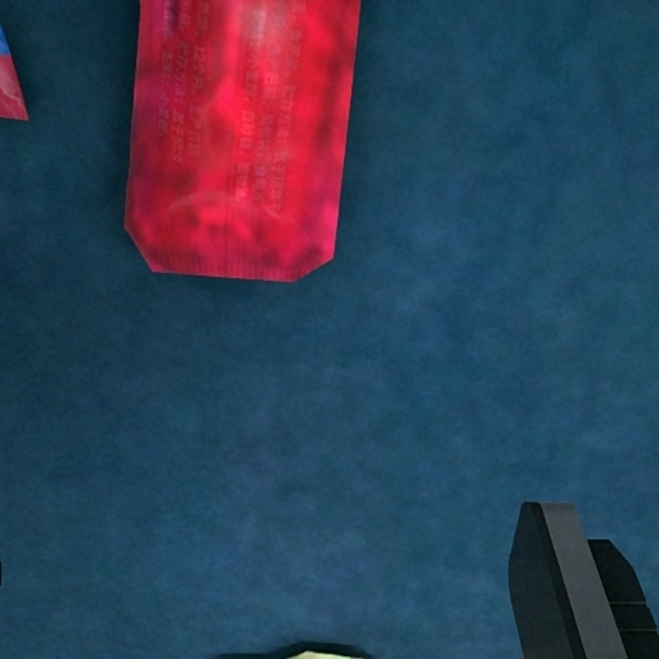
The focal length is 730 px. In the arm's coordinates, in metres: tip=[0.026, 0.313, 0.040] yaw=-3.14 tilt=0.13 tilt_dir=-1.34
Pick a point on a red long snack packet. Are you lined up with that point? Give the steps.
Red long snack packet: pixel (198, 98)
Going straight down, the gripper lands at: (294, 276)
Gap right in the picture ~ -0.019 m
Gap up in the picture ~ 0.052 m
Picture right, in the arm's axes = (cos(yaw), sin(yaw)) = (cos(-3.14), sin(-3.14)) = (-1.000, -0.002)
Picture up, in the arm's axes = (-sin(yaw), cos(yaw)) = (0.002, -1.000)
Move = gap right * picture right + gap up * picture up = -0.019 * (-1.000, -0.002) + 0.052 * (0.002, -1.000) = (0.019, -0.052) m
Target = tip + move = (0.026, 0.313) + (0.019, -0.052) = (0.045, 0.261) m
Length of the move = sqrt(0.019**2 + (-0.052)**2) = 0.055 m
Lined up (within 0.02 m)? 0.055 >= 0.02, so no
